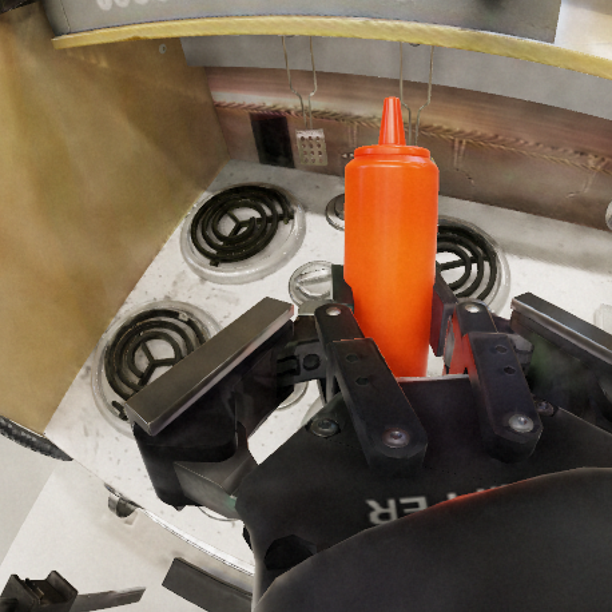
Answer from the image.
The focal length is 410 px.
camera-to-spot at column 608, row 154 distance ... 0.283 metres
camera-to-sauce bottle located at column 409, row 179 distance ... 0.126 metres
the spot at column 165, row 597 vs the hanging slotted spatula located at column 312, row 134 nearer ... the hanging slotted spatula located at column 312, row 134
